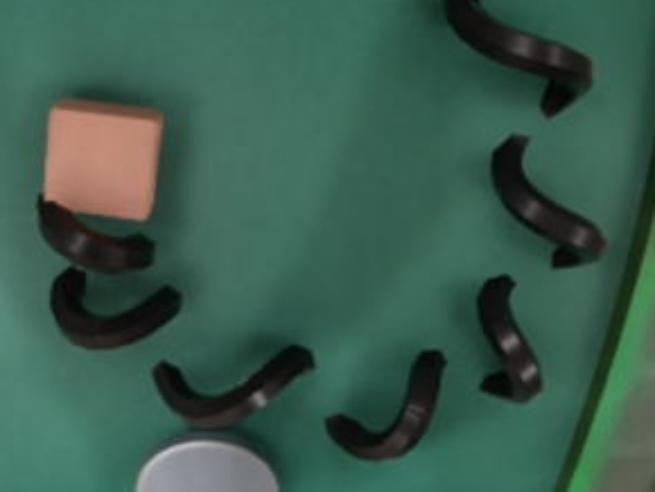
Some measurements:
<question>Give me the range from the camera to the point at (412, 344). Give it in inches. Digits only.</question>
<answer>3.7</answer>
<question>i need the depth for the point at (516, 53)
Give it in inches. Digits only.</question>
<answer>2.8</answer>
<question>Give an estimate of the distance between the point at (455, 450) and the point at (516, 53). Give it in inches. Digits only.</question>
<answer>2.3</answer>
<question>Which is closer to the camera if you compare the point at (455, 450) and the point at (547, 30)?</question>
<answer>point at (547, 30)</answer>
